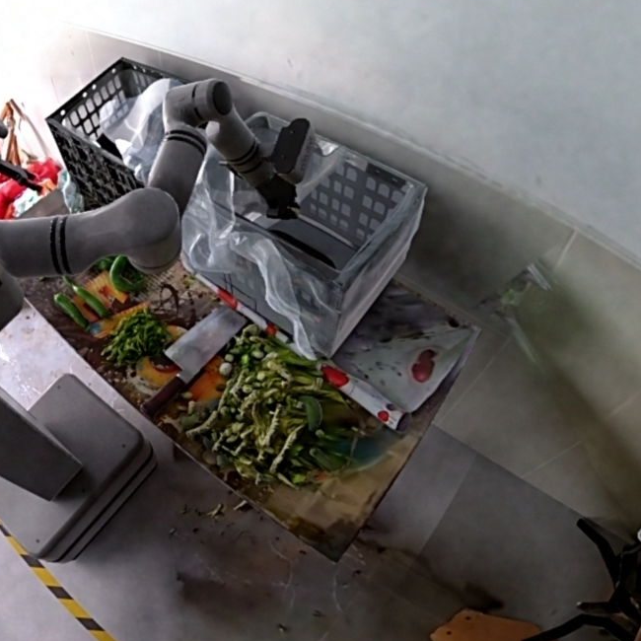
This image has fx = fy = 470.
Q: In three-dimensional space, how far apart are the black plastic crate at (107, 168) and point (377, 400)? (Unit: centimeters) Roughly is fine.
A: 78 cm
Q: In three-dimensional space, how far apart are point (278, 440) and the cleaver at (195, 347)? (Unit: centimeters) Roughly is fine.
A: 27 cm
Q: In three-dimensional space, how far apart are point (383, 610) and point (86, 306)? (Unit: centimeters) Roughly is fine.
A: 129 cm
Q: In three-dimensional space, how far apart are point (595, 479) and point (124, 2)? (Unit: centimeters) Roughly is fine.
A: 209 cm
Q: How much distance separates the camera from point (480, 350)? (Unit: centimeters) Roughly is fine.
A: 126 cm
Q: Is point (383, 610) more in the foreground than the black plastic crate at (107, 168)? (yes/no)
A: no
